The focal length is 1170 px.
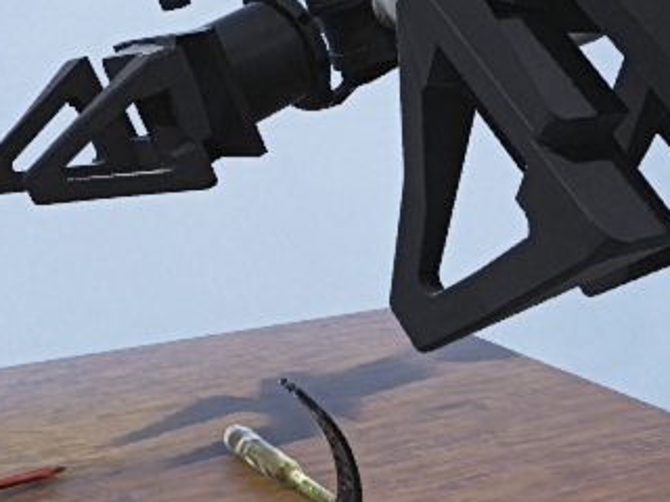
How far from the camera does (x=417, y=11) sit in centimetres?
21.0

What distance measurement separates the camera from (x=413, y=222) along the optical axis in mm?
242

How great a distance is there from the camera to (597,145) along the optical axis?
200 mm

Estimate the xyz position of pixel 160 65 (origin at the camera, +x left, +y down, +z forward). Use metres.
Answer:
(0.077, -0.083, 0.528)

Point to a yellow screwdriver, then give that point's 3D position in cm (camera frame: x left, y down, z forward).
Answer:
(285, 473), at (2.2, 10.6, 58.1)

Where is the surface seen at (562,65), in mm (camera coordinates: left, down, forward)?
(-40, -32, 200)

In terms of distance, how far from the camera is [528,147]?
0.192 m

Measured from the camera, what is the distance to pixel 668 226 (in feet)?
0.630

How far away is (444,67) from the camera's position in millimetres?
213

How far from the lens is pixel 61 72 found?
59.8 centimetres

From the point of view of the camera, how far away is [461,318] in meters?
0.236
